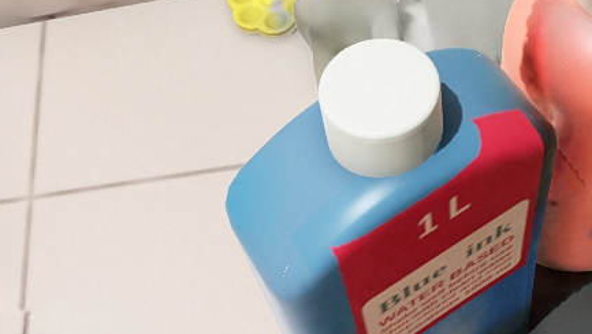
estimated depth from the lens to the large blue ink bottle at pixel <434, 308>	12.8 inches
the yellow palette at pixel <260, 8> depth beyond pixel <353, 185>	24.1 inches
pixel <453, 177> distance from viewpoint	10.0 inches
